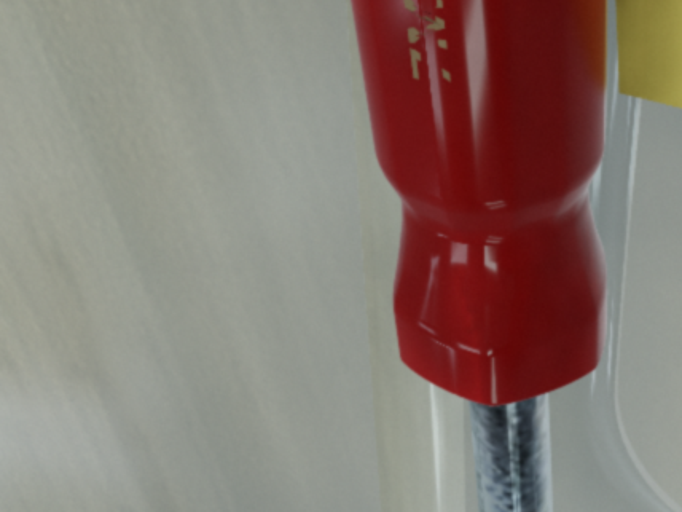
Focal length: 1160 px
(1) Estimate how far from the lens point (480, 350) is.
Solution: approx. 13.7 centimetres
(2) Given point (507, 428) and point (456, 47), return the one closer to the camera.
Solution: point (456, 47)
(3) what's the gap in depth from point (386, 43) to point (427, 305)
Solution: approx. 2.1 centimetres
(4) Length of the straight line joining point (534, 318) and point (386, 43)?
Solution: approx. 3.8 centimetres
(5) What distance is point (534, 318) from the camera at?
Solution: approx. 13.6 centimetres
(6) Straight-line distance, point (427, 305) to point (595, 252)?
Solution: approx. 2.1 centimetres
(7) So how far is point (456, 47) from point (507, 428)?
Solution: approx. 6.3 centimetres
